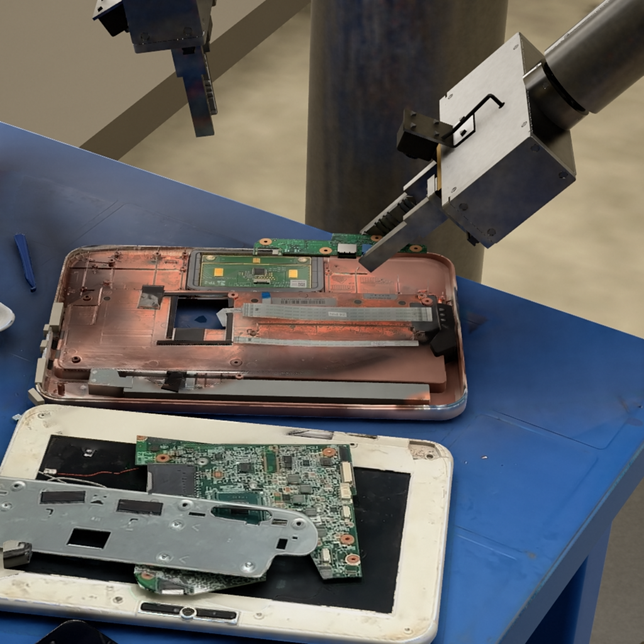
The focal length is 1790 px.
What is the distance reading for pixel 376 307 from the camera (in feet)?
4.10

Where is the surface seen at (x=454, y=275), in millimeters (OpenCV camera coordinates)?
(95, -33, 1285)

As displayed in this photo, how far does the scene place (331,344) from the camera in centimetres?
121.1

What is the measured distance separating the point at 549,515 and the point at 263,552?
188mm

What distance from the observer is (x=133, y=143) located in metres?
3.02

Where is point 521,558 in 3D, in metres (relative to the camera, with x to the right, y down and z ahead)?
(0.118, 0.140, 1.058)

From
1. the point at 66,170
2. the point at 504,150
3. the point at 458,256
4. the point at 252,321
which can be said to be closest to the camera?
the point at 504,150

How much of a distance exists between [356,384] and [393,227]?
115 mm

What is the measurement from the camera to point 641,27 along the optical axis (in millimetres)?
1082

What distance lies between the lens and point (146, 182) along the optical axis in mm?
1406

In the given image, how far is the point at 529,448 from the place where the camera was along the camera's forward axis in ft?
3.75

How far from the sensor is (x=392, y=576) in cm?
102.5

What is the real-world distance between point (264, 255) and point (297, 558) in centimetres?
33.7

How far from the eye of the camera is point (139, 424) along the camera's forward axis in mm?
1132

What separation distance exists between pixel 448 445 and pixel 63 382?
254 mm

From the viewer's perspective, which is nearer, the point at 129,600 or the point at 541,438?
the point at 129,600

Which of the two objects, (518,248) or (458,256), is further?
(518,248)
